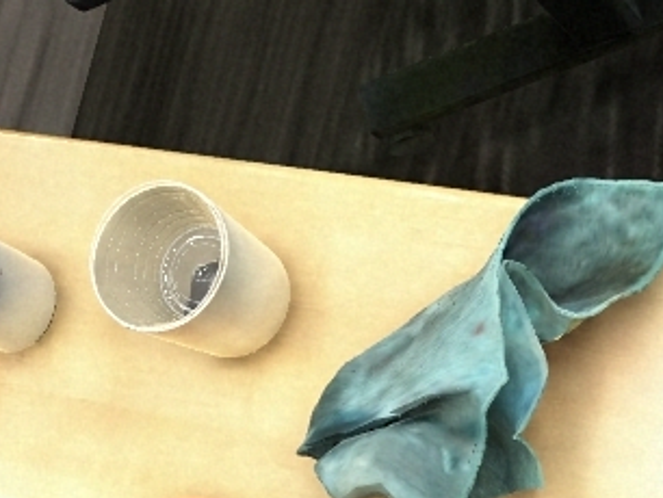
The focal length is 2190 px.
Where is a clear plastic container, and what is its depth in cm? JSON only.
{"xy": [161, 230], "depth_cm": 144.5}
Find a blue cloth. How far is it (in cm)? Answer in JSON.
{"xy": [436, 379], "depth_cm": 132.9}
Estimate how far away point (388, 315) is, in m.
1.45
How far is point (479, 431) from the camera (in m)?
1.33
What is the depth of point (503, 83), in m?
2.33
